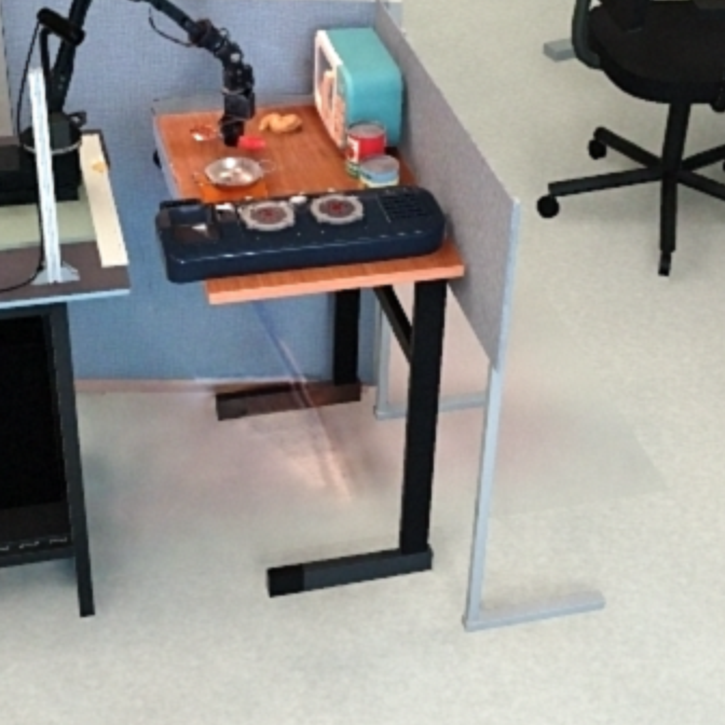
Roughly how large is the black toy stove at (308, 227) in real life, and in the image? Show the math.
Actual size ≈ 45.5 cm
Endpoints: (157, 244), (444, 212)
Size in pixels = √((444 - 157)² + (244 - 212)²) = 289 px
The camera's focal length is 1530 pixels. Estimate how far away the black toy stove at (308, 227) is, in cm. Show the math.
Depth = focal length × actual size / size in pixels = 1530 × 45.5 / 289 = 240.9 cm
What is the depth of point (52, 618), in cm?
264.2
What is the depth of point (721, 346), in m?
3.438
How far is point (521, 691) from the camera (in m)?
2.557
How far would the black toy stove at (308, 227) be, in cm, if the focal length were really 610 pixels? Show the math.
Depth = focal length × actual size / size in pixels = 610 × 45.5 / 289 = 96.0 cm
